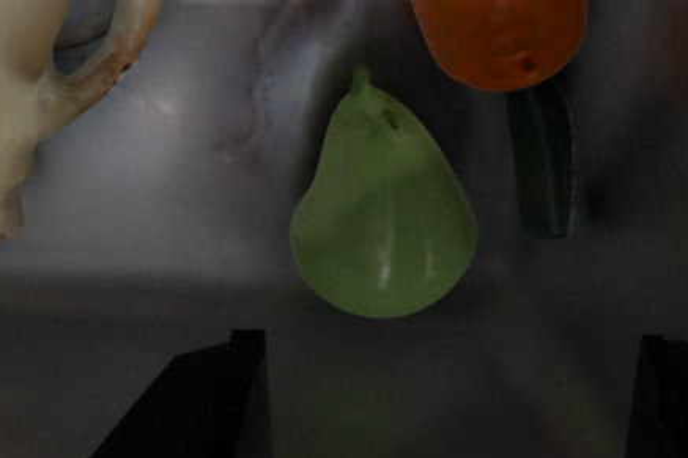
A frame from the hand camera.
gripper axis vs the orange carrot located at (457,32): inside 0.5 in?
No
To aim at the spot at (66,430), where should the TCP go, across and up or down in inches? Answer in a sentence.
For a straight-on approach to the spot at (66,430), shift the end effector 2.5 in left and 1.3 in down.
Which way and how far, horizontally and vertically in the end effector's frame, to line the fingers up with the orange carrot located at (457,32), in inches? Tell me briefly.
It's 0.1 in right and 1.1 in up.
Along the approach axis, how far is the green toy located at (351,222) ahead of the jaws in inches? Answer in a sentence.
Counting only the direction the gripper points, the green toy located at (351,222) is ahead of the jaw tips by 2.2 in.
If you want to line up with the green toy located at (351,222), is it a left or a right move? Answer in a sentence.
The green toy located at (351,222) is positioned to the gripper's left.
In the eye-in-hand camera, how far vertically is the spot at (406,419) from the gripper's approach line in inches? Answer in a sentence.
Looking through the wrist camera, the vertical separation between the gripper's forward line and the spot at (406,419) is 1.7 in down.
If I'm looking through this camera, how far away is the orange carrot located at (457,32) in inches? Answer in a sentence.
The z-distance from the camera to the orange carrot located at (457,32) is 7.6 in.
